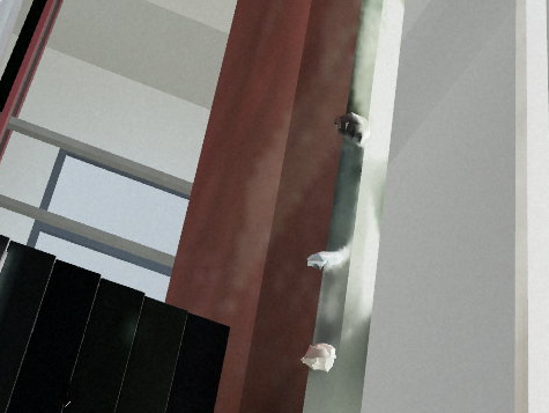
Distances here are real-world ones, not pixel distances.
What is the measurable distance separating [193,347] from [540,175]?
42.6 centimetres

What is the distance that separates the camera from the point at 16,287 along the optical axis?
70.1 centimetres

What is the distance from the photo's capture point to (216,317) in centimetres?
111.2

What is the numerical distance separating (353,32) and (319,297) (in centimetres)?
30.0

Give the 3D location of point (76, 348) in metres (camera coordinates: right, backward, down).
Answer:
(-0.126, -0.697, 0.091)

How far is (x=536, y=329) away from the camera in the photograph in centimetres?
91.0

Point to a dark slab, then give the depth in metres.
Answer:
(30, 277), 0.709 metres

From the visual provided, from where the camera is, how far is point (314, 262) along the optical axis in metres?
0.807

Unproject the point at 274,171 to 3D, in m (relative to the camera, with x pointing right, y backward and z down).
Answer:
(0.000, -1.095, -0.034)

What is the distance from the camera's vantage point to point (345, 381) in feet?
2.568

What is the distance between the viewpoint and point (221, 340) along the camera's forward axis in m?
0.754

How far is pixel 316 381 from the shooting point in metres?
0.748

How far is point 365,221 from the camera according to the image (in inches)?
34.56
